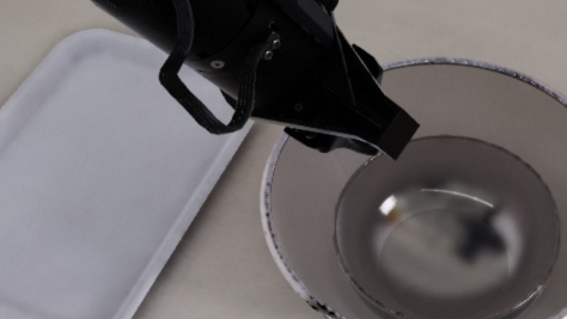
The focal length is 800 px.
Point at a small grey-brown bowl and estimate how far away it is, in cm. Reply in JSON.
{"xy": [483, 241], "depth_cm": 52.0}
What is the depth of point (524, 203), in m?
0.51
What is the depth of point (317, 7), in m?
0.37
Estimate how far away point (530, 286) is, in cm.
48.3
